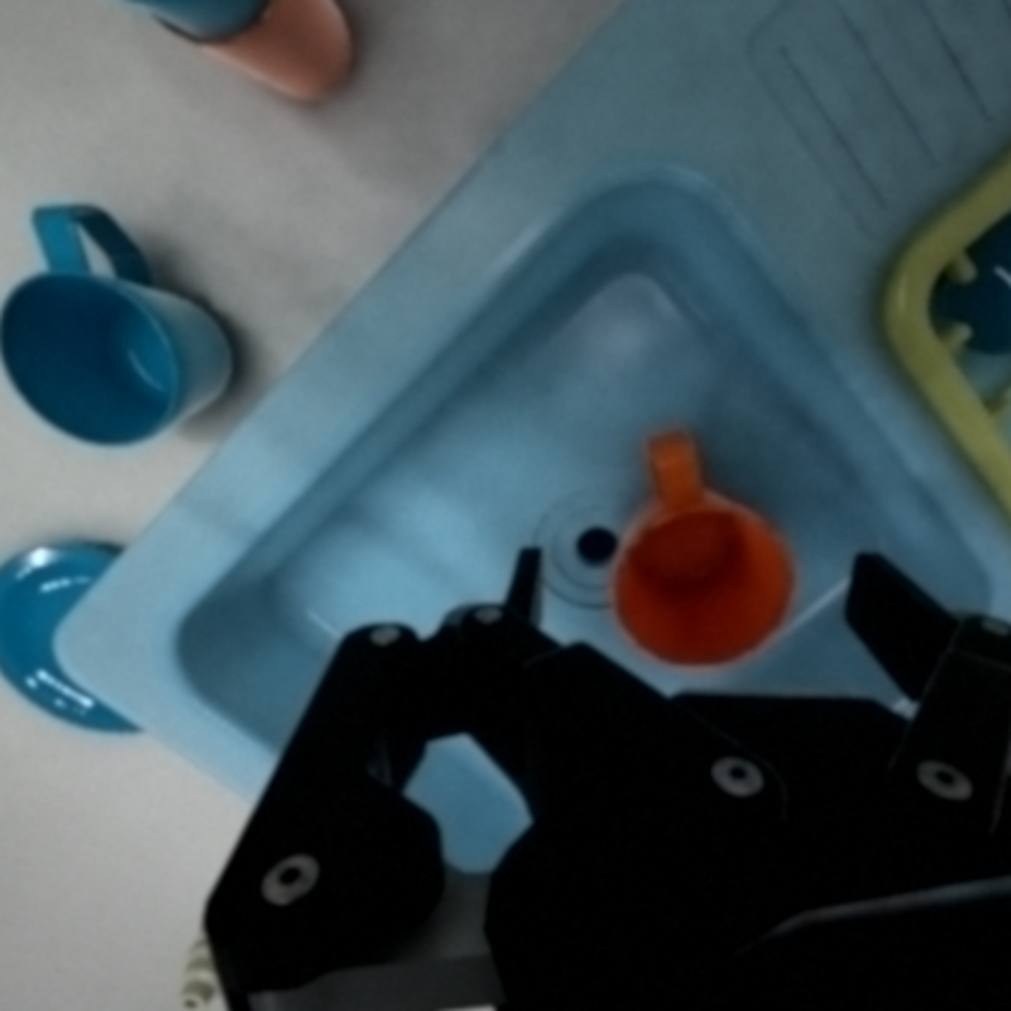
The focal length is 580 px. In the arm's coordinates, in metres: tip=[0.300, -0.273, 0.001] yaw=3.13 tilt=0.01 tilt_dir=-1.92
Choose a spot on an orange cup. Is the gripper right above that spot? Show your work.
Orange cup: pixel (728, 560)
Going straight down, the gripper lands at: (669, 513)
Error right in the picture ≈ 0.023 m
Error up in the picture ≈ -0.017 m
Picture right, in the arm's axes = (cos(yaw), sin(yaw)) = (cos(3.13), sin(3.13)) = (-1.000, 0.012)
Picture up, in the arm's axes = (-sin(yaw), cos(yaw)) = (-0.012, -1.000)
Move = error right × picture right + error up × picture up = 0.023 × (-1.000, 0.012) + (-0.017) × (-0.012, -1.000) = (-0.023, 0.017) m
New position = tip + move = (0.300, -0.273) + (-0.023, 0.017) = (0.277, -0.256) m
Length of the move = √((-0.023)² + 0.017²) = 0.029 m
Lined up (within 0.02 m)? 0.029 ≥ 0.02, so no
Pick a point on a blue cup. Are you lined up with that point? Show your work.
Blue cup: pixel (121, 342)
Going straight down, the gripper lands at: (669, 513)
Error right in the picture ≈ -0.210 m
Error up in the picture ≈ 0.052 m
Picture right, in the arm's axes = (cos(yaw), sin(yaw)) = (cos(3.13), sin(3.13)) = (-1.000, 0.012)
Picture up, in the arm's axes = (-sin(yaw), cos(yaw)) = (-0.012, -1.000)
Move = error right × picture right + error up × picture up = -0.210 × (-1.000, 0.012) + 0.052 × (-0.012, -1.000) = (0.209, -0.055) m
New position = tip + move = (0.300, -0.273) + (0.209, -0.055) = (0.509, -0.328) m
Length of the move = √(0.209² + (-0.055)²) = 0.216 m
Lined up (within 0.02 m)? 0.216 ≥ 0.02, so no
